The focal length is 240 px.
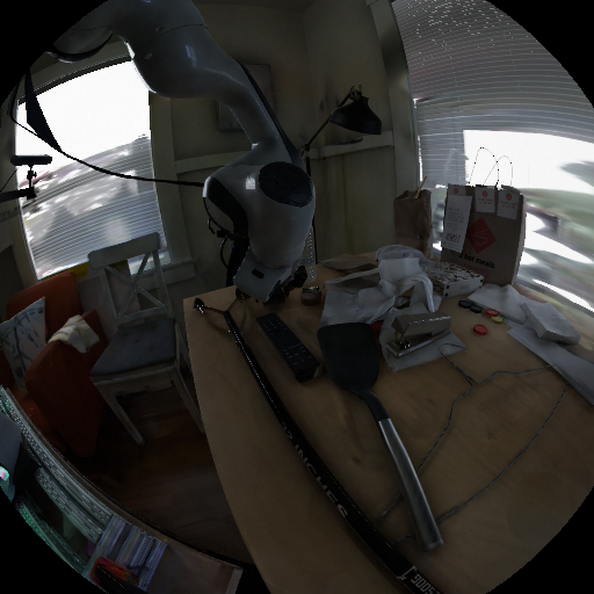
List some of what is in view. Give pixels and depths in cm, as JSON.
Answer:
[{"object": "white napkin", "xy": [393, 268], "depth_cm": 54.0}, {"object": "white paper sheet", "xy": [557, 357], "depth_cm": 25.3}, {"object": "large paper bag", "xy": [477, 241], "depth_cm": 55.9}, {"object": "dark spatula", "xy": [362, 356], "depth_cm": 34.9}, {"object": "lamp", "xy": [360, 113], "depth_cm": 63.9}, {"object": "long black stick", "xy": [375, 540], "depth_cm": 12.0}]

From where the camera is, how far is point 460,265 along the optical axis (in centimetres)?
62.6

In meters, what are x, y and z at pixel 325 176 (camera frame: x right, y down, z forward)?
(0.183, -0.774, 1.426)

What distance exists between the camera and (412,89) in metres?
0.67

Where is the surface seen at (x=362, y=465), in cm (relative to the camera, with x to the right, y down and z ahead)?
(7.0, 18.1, 21.0)

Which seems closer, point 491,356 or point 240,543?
point 491,356

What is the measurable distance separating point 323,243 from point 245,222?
1.40 metres

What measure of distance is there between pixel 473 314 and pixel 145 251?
4.349 ft

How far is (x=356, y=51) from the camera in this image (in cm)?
76.8

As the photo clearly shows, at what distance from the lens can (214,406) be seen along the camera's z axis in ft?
1.00

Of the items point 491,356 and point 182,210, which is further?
point 182,210

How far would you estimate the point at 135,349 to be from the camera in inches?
34.57

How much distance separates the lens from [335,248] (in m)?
1.57

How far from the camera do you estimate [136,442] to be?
0.90 m

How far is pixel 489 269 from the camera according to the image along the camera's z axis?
54.2 cm

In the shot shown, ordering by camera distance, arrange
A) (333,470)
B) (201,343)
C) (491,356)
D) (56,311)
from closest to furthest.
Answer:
(333,470), (491,356), (201,343), (56,311)

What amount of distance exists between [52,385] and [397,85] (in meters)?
1.77

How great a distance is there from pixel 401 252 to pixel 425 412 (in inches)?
21.83
